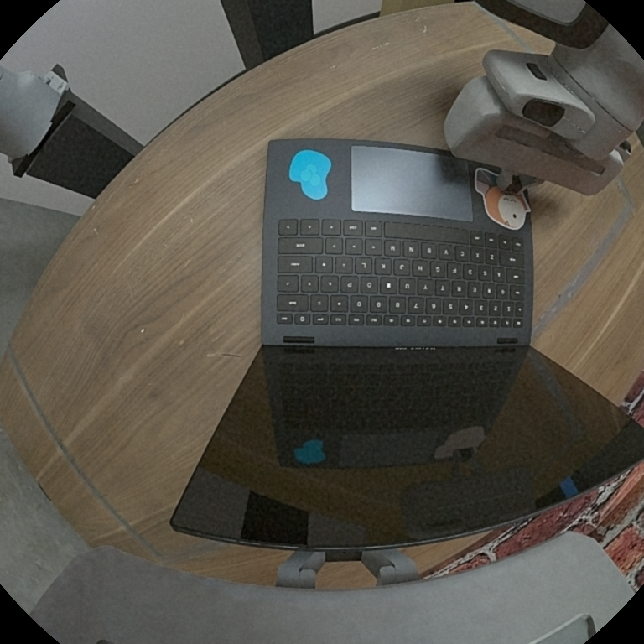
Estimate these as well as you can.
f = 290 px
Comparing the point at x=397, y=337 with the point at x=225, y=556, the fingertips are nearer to the point at x=397, y=337.
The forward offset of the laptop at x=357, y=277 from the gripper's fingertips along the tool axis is 16.8 cm.
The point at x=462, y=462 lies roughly 6.7 cm from the fingertips.
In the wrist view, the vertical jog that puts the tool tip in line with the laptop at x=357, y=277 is 11.8 cm up.
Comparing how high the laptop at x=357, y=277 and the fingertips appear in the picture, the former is higher.
